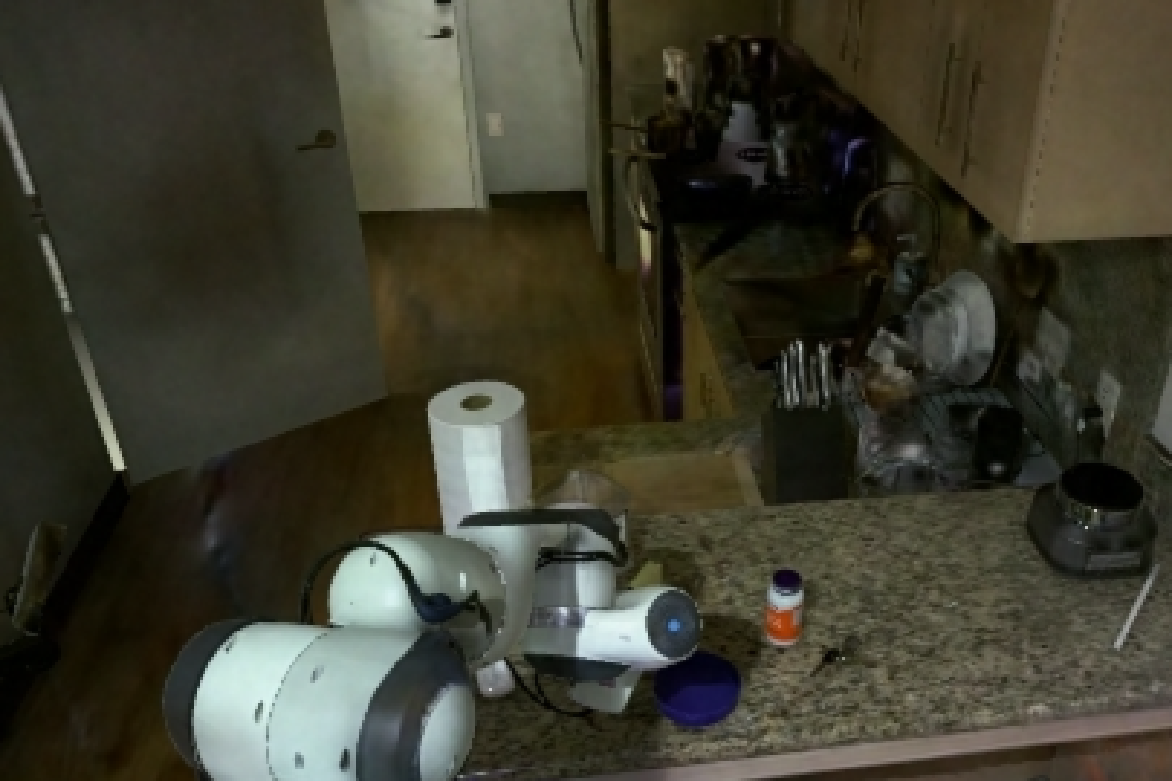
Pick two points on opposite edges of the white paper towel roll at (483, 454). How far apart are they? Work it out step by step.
True span ≈ 13.1 cm
Edges: (434, 461), (529, 448)
Span in the image = √((529 − 434)² + (461 − 448)²) = 96 px
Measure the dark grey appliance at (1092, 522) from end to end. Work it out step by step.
True span ≈ 19.9 cm
Edges: (1024, 522), (1156, 522)
Span in the image = 1156 − 1024 = 132 px
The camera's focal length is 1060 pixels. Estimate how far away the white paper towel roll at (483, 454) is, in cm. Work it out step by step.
Depth = focal length × true span / span in the image = 1060 × 13.1 / 96 = 144.6 cm
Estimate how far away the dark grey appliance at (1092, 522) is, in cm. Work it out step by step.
Depth = focal length × true span / span in the image = 1060 × 19.9 / 132 = 159.8 cm
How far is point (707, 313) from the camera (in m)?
2.658
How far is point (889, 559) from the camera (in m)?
1.670
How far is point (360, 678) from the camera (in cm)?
68.5
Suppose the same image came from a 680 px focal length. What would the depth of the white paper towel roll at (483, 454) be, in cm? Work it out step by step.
Depth = focal length × true span / span in the image = 680 × 13.1 / 96 = 92.8 cm
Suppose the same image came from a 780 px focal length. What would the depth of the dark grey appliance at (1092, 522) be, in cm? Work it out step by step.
Depth = focal length × true span / span in the image = 780 × 19.9 / 132 = 117.6 cm
